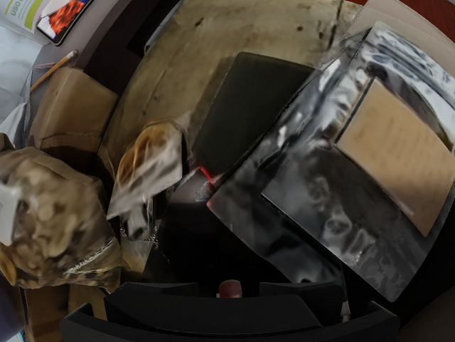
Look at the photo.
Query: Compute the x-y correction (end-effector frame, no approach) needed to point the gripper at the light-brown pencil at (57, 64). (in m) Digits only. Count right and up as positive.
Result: (-0.213, 0.223)
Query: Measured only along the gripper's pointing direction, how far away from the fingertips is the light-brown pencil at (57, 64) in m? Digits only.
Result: 0.010
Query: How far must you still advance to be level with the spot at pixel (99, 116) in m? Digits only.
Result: 0.075
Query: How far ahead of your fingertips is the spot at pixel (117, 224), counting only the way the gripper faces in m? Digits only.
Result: 0.079
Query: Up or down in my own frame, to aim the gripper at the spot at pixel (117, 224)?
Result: up
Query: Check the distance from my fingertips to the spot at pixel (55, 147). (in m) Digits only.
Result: 0.235
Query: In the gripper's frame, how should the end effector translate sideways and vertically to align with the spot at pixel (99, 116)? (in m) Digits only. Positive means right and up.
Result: (-0.169, 0.169)
